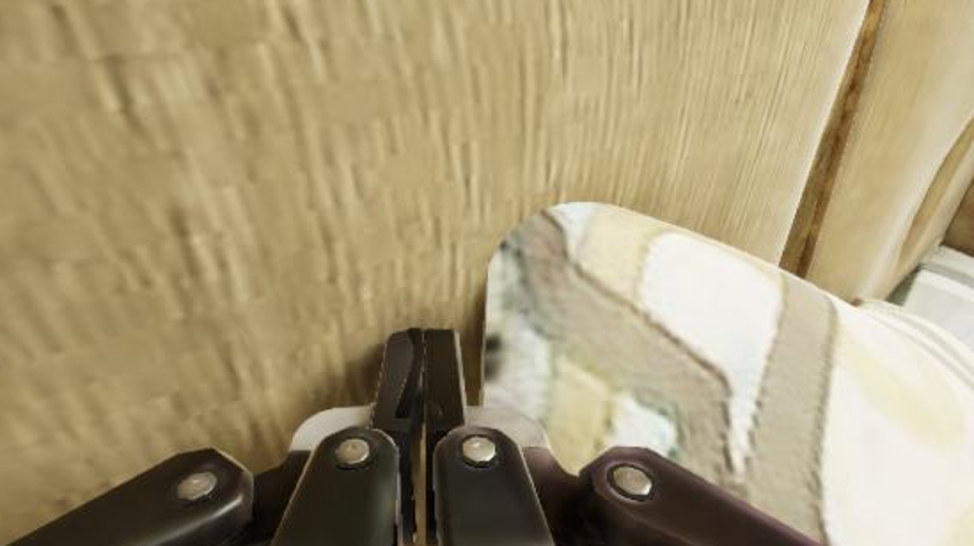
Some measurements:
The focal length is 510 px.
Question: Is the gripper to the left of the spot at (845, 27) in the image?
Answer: Yes

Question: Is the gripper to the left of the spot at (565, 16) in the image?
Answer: Yes

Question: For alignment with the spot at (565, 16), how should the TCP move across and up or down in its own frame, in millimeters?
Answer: 27mm to the right / 72mm up

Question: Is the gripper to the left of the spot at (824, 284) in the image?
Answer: Yes

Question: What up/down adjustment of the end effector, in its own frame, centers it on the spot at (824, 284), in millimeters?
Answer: 59mm down

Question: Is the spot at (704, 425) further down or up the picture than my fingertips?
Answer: Down

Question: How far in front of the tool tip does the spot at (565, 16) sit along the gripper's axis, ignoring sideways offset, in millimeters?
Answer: 7mm

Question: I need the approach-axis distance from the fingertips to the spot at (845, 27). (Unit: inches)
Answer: 3.4in

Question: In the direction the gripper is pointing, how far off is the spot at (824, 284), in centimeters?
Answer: 20.8cm

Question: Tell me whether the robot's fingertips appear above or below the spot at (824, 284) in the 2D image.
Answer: Below

